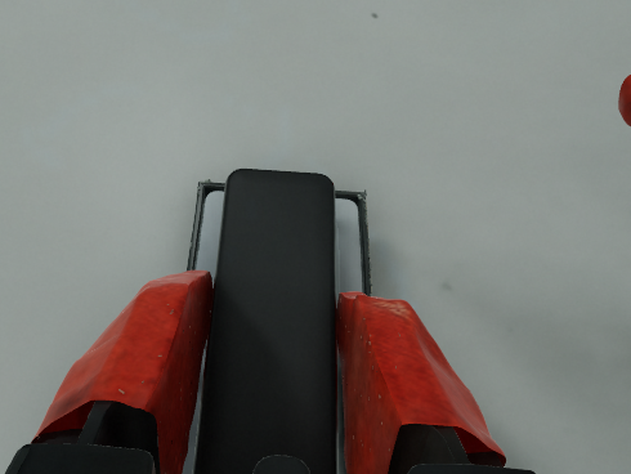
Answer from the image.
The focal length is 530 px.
**Question:** From where the camera is, is the point at (577, 148) the more distant one compared to the point at (142, 274)?
**Answer:** Yes

**Question:** Depth to the point at (28, 156), please. Use meters.
**Answer:** Approximately 0.169 metres

**Question:** distance from camera to the point at (107, 3)? Use meters.
**Answer:** Approximately 0.212 metres

**Question:** Is it the case that the point at (468, 285) lies farther from the camera than the point at (232, 402)?
**Answer:** Yes

**Question:** how far is it the point at (468, 285) to the point at (107, 3)
Use meters.
**Answer:** Approximately 0.174 metres

**Question:** Give me the range from the camera to the point at (358, 43). Use meters.
**Answer:** Approximately 0.217 metres

**Question:** I'd like to know the distance between the point at (358, 43) and the point at (142, 274). Use meters.
**Answer:** Approximately 0.128 metres

